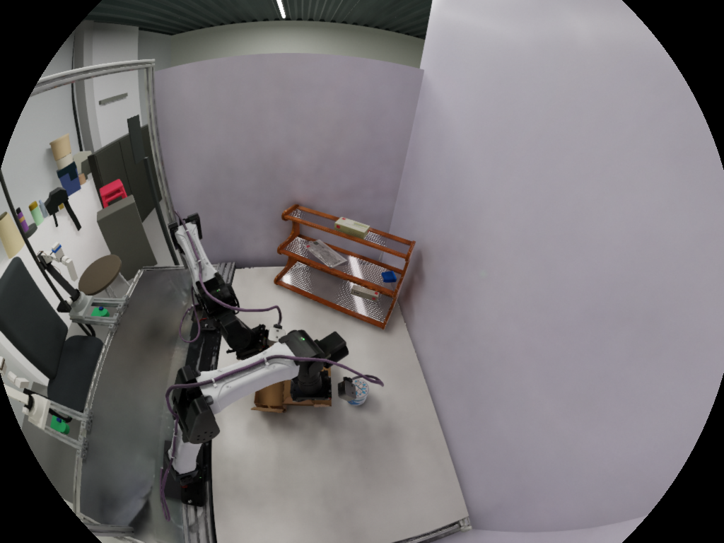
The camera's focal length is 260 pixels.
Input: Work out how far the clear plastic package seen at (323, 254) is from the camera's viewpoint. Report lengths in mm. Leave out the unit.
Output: 987
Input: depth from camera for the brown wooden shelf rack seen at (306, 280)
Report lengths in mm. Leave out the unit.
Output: 1072
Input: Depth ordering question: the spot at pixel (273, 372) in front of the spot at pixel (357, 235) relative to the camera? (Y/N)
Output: Y
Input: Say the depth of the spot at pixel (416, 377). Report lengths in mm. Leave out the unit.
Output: 826
